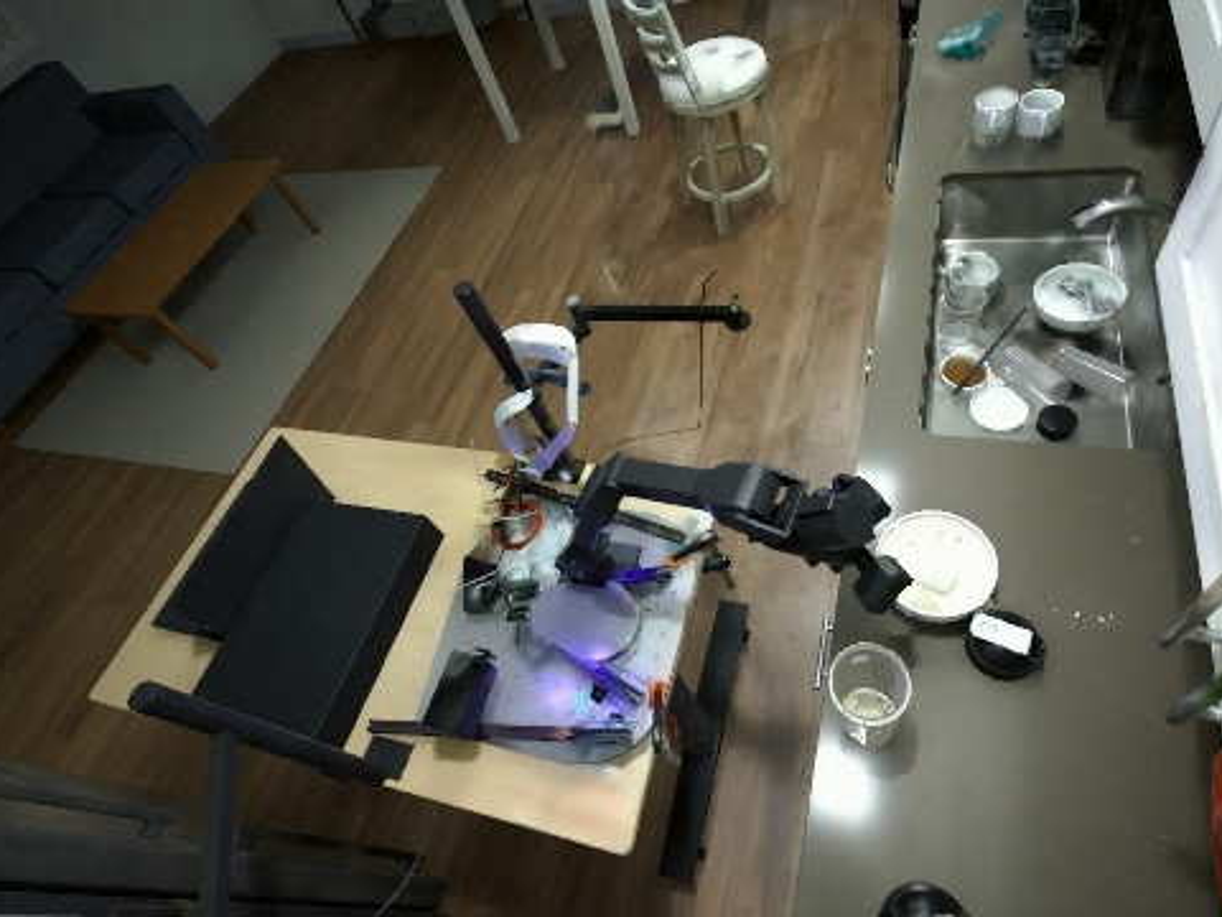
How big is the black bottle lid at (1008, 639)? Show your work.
Physical size: about 9.5 cm
Opposite edges: (979, 669), (1027, 621)
Apparent size = sqrt((1027 - 979)^2 + (669 - 621)^2) = 68 px
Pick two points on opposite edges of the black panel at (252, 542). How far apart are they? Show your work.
Physical size: about 42.1 cm
Opposite edges: (187, 633), (308, 466)
Apparent size = sqrt((308 - 187)^2 + (633 - 466)^2) = 206 px
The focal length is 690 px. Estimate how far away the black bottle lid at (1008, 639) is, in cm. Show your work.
Distance = focal length * physical size / apparent size = 690 * 9.5 / 68 = 96.4 cm
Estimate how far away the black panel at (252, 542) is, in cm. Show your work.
Distance = focal length * physical size / apparent size = 690 * 42.1 / 206 = 141.0 cm
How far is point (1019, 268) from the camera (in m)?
1.591
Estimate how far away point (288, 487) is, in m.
1.409
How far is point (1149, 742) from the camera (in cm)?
86.2
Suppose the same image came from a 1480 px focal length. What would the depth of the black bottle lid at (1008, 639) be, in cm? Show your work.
Distance = focal length * physical size / apparent size = 1480 * 9.5 / 68 = 206.8 cm
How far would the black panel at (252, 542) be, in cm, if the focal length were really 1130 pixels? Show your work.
Distance = focal length * physical size / apparent size = 1130 * 42.1 / 206 = 230.9 cm
